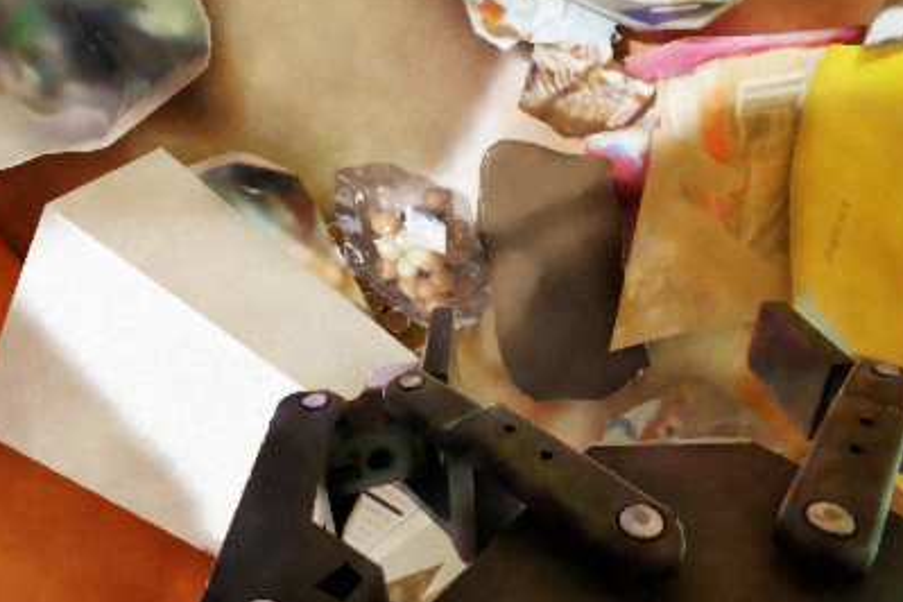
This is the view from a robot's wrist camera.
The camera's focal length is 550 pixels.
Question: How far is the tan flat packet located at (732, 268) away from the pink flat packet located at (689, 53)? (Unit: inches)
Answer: 3.4

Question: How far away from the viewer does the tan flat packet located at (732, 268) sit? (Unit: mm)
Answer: 236

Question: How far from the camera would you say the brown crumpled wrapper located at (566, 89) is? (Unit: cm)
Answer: 19.2

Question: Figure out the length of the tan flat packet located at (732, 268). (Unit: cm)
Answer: 10.3

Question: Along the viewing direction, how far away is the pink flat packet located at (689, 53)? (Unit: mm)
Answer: 207

